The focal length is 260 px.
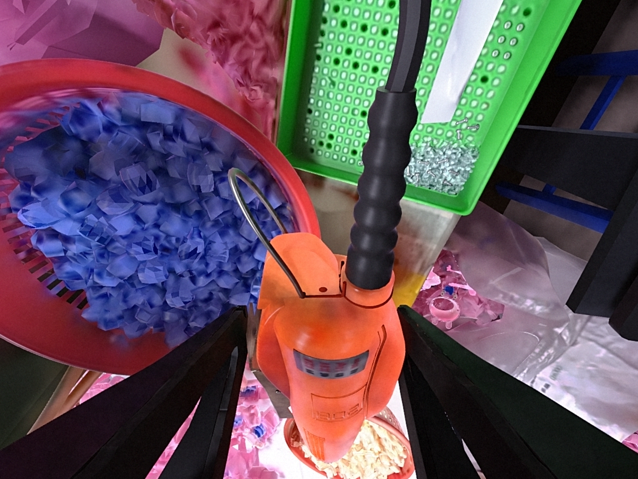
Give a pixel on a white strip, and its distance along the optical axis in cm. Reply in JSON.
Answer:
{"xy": [479, 3], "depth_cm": 15.1}

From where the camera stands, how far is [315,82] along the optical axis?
192 millimetres

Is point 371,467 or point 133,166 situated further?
point 371,467

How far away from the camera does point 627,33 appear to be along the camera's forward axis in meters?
0.571

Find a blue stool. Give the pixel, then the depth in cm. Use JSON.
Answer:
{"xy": [620, 71], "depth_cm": 46.6}

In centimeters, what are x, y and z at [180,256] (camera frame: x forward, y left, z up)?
(18.8, 10.2, -1.3)

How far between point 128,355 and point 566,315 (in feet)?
1.989

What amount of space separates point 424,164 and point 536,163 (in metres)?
0.246

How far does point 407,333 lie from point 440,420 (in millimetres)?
25

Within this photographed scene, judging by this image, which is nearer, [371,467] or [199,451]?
[199,451]

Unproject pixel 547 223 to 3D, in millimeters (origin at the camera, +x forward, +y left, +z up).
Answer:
(767, -687, 46)

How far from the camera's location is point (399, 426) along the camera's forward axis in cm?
25.7

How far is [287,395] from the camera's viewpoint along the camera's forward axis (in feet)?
0.321

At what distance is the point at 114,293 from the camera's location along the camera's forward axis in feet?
0.706

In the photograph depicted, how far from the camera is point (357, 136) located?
0.200 metres

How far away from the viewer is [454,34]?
0.521ft

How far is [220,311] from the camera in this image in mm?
240

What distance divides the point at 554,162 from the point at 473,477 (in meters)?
0.358

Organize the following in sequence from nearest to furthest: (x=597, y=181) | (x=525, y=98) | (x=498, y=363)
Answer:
(x=525, y=98), (x=597, y=181), (x=498, y=363)
